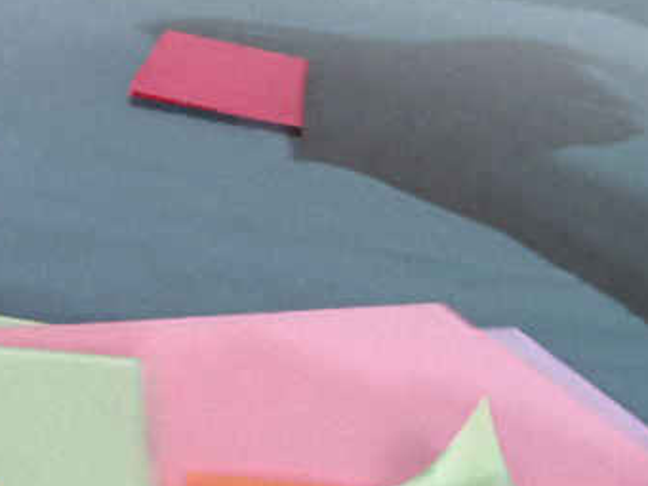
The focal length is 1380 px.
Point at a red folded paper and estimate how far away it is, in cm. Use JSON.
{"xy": [199, 84], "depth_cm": 29.8}
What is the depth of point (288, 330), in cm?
18.2
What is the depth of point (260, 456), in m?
0.147
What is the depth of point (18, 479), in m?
0.131
